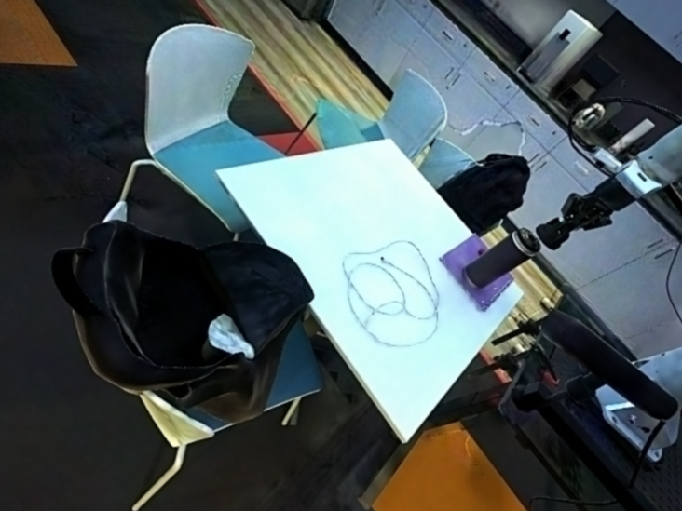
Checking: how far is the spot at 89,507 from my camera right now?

38.6in

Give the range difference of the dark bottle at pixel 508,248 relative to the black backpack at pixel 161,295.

10.7in

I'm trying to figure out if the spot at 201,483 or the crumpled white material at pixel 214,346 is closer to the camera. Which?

the crumpled white material at pixel 214,346

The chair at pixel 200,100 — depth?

49.5in

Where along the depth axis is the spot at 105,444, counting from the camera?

42.1in

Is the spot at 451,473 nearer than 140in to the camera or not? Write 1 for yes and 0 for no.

1

